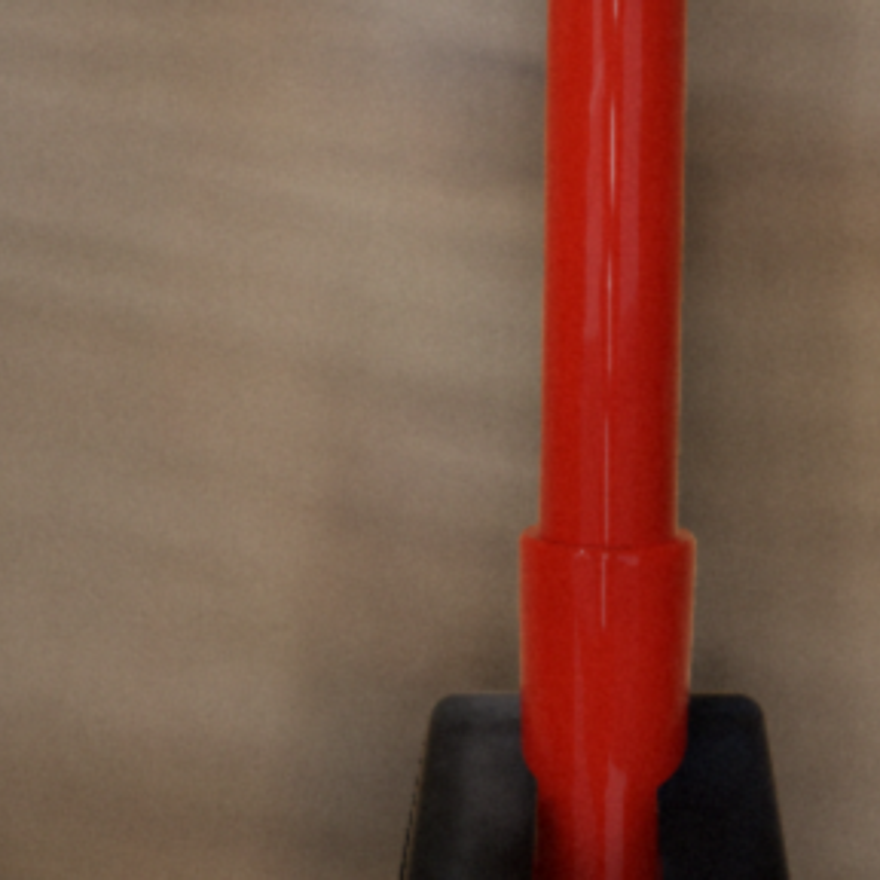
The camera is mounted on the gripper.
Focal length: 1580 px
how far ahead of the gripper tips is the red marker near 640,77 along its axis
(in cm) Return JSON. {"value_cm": 0.7}
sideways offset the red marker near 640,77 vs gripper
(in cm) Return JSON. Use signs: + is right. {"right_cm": 0.2}
